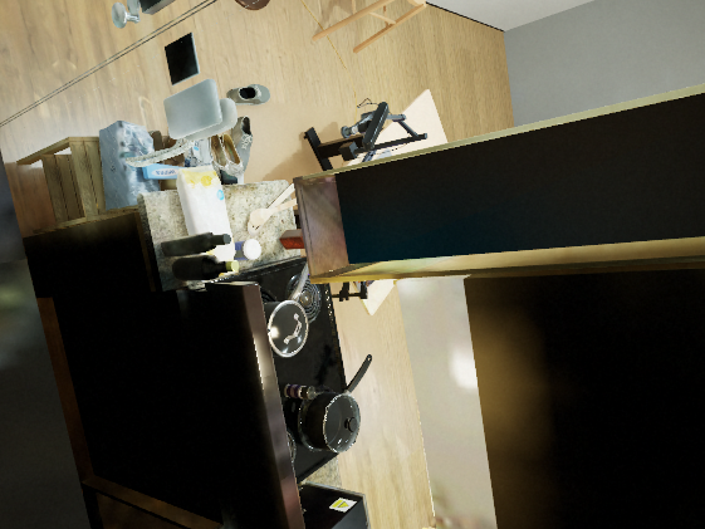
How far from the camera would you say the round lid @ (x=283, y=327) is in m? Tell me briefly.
1.7 m or so.
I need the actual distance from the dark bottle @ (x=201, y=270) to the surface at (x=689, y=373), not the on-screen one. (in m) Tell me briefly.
Roughly 1.2 m.
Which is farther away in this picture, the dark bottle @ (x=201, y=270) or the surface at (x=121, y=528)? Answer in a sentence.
The more distant is the surface at (x=121, y=528).
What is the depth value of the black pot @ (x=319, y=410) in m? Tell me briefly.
Approximately 1.9 m.
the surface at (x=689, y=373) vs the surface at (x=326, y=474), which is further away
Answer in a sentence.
I'd go with the surface at (x=326, y=474).
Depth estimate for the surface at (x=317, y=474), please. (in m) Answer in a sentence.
The surface at (x=317, y=474) sits about 2.0 m away.
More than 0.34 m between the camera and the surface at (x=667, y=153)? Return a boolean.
true
